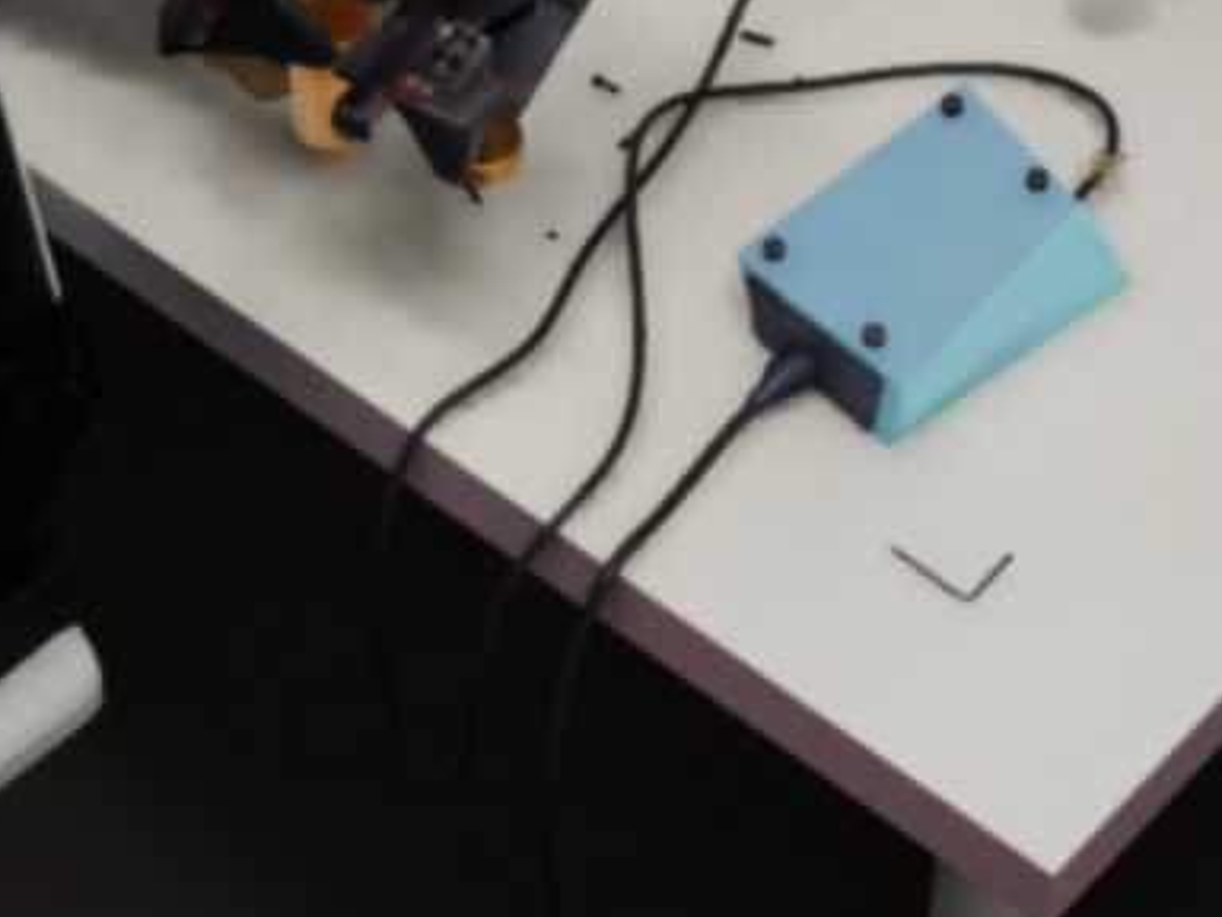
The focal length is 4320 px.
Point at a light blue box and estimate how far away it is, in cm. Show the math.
Position in the image: (902, 291)
Edges: (754, 402), (1056, 176)
Apparent size = sqrt((1056 - 754)^2 + (402 - 176)^2) = 377 px
Real size ≈ 15.5 cm
Distance from the camera = focal length * real size / apparent size = 4320 * 15.5 / 377 = 177.6 cm
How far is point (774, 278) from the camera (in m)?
1.70
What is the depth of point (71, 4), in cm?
187.0
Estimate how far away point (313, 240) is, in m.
1.77
